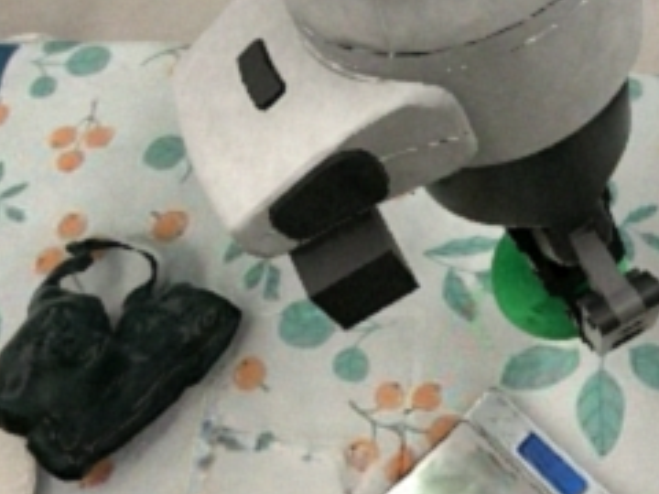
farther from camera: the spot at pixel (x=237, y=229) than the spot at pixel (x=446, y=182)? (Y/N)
N
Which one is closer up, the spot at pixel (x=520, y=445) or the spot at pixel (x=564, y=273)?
the spot at pixel (x=564, y=273)
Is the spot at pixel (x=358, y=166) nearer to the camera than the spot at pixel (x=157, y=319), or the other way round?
the spot at pixel (x=358, y=166)
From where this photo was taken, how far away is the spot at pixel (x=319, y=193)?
19.3 cm
